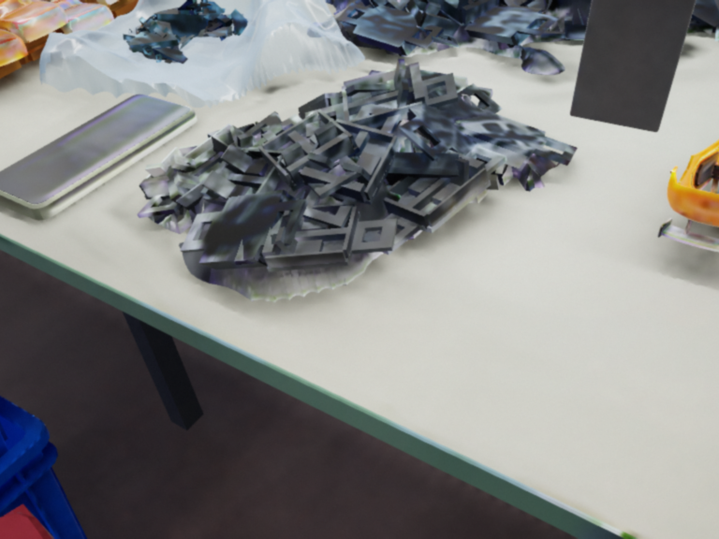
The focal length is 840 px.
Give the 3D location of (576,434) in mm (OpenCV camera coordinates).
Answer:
(97, 74, 372)

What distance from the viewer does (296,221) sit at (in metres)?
0.463

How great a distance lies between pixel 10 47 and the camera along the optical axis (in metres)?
0.804

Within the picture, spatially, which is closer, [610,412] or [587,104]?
[587,104]

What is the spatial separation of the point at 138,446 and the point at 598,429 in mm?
1134

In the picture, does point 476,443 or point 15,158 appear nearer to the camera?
point 476,443

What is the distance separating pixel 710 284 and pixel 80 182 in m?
0.434

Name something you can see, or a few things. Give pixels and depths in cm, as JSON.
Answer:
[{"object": "grey phone", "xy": [57, 189], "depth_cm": 61.2}]

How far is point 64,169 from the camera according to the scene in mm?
635

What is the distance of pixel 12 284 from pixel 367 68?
135.3 cm

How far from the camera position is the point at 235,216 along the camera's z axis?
0.500m

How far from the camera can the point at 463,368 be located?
41.7cm

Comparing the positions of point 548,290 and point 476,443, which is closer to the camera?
point 476,443

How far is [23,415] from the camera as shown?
3.195ft

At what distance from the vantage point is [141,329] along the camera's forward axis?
126.3cm

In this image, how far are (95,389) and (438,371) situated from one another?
1.217 metres

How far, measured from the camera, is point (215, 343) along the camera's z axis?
47.0 cm

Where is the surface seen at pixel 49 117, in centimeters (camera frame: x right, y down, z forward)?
(-27.3, -13.4, 74.9)
